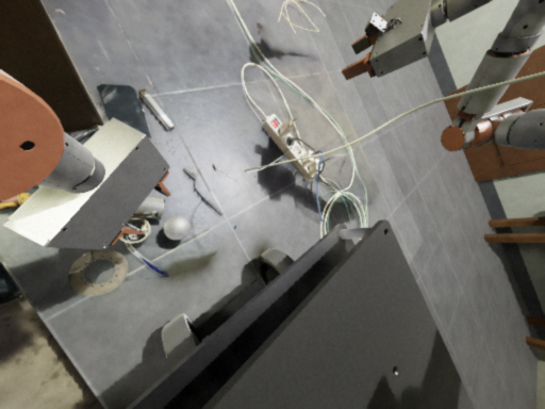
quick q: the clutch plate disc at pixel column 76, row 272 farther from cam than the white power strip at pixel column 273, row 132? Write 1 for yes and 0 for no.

0

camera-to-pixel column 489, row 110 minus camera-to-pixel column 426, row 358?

approximately 7.6 cm

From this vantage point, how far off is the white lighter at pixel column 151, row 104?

approximately 49.1 cm

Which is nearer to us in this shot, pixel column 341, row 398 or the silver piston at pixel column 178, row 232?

pixel column 341, row 398

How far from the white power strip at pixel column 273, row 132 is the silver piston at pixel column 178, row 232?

approximately 45.7 cm

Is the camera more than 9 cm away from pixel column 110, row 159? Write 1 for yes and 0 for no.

1

